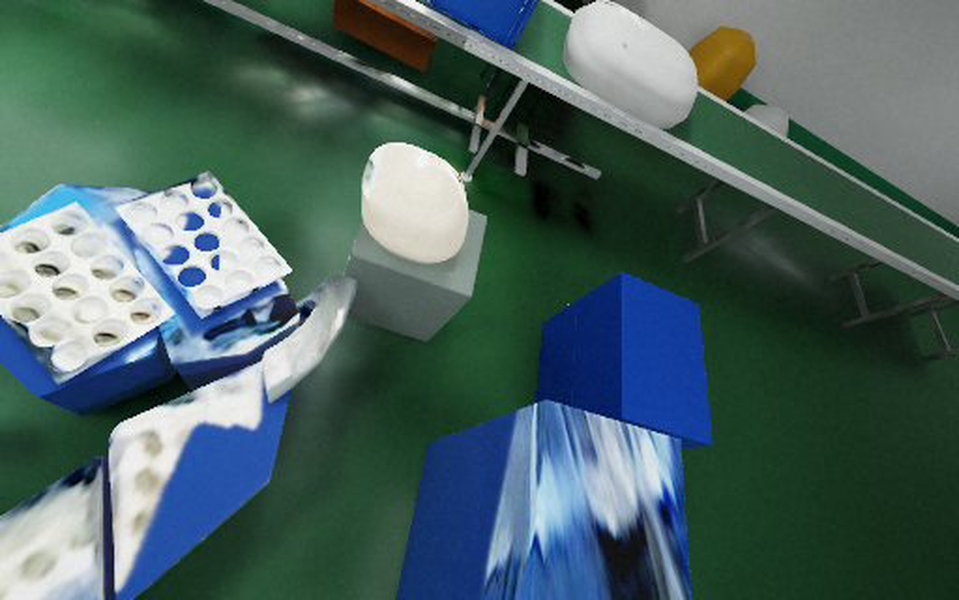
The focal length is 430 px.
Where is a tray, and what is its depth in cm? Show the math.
Location: (236, 269)
Edges: (163, 187), (247, 294)
Size in pixels = sqrt((247 - 163)**2 + (294 - 187)**2) = 136 px
Real size ~ 44.9 cm
Distance = focal length * real size / size in pixels = 430 * 44.9 / 136 = 142.0 cm
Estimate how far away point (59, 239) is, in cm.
123.5
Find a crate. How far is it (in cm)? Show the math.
Location: (188, 447)
Edges: (137, 416), (226, 519)
Size in pixels = sqrt((226 - 137)**2 + (519 - 416)**2) = 136 px
Real size ~ 37.0 cm
Distance = focal length * real size / size in pixels = 430 * 37.0 / 136 = 117.0 cm
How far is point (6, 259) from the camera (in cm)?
118.3
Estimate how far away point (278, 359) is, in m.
1.332
